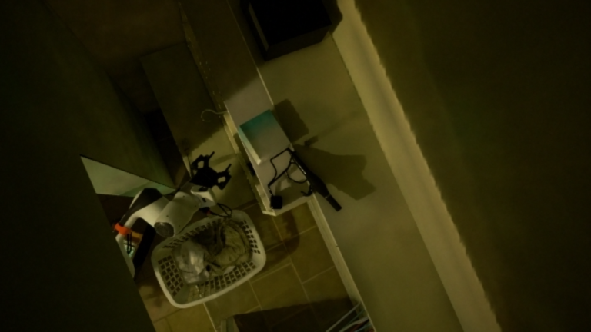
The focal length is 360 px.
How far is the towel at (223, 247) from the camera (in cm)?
227.5
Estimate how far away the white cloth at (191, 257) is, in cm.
216.0
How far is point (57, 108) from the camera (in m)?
0.717
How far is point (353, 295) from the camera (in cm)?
238.9
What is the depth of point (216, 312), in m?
2.280
